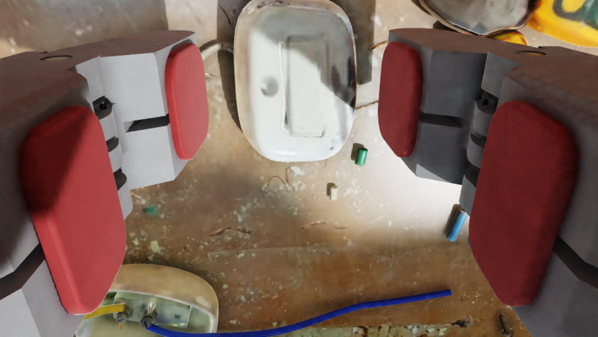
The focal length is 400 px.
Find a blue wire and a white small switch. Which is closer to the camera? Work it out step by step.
Blue wire: pixel (375, 303), depth ~ 21.1 cm
White small switch: pixel (313, 96), depth ~ 13.7 cm
Depths: 13.7 < 21.1
Closer: white small switch
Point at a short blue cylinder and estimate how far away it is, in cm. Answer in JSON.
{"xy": [460, 217], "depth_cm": 19.1}
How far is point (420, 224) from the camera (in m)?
0.197
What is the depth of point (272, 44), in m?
0.133
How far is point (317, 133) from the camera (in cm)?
14.0
